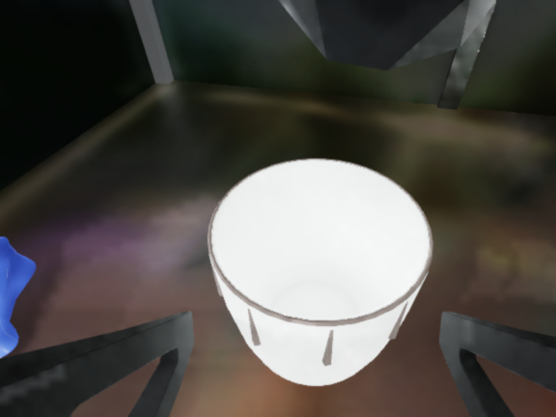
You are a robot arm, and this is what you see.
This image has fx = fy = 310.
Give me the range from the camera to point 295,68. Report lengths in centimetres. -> 37.1 centimetres
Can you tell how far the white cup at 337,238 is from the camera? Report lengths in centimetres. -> 16.4 centimetres
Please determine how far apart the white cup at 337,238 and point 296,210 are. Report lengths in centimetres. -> 2.8 centimetres
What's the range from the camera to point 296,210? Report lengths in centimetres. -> 15.6 centimetres
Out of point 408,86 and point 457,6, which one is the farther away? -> point 408,86
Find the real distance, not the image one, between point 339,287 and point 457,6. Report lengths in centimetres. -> 17.1 centimetres
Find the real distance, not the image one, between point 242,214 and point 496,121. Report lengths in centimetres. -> 32.7 centimetres
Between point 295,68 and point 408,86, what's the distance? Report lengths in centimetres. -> 13.4 centimetres
